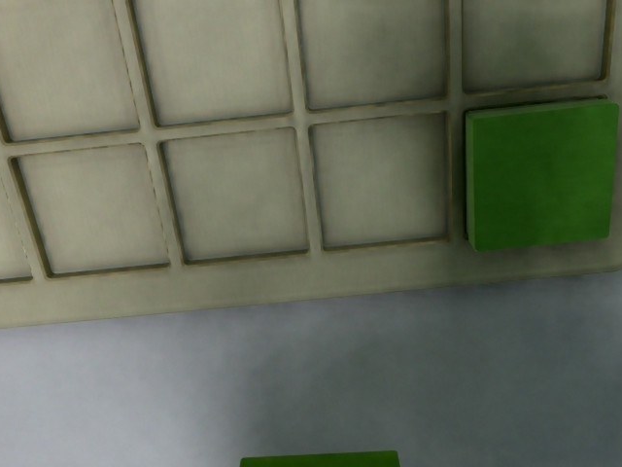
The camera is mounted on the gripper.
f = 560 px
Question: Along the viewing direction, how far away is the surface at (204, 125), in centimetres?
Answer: 10.5 cm

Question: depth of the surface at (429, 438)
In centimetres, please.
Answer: 14.0 cm

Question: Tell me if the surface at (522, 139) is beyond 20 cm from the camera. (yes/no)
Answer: No

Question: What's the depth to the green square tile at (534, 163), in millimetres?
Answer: 98 mm

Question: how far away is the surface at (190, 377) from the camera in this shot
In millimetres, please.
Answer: 134 mm

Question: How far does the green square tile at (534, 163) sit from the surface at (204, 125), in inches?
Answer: 2.4 in

